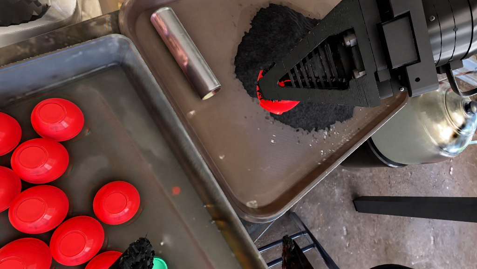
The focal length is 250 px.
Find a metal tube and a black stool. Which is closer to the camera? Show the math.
Metal tube: pixel (175, 42), depth ≈ 28.0 cm
Black stool: pixel (309, 237), depth ≈ 68.1 cm
Comparison: 28.0 < 68.1
Closer to the camera: metal tube
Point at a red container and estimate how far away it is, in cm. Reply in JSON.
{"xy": [44, 116], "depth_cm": 21.8}
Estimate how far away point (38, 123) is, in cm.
21.8
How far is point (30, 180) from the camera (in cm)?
21.6
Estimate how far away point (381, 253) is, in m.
0.855
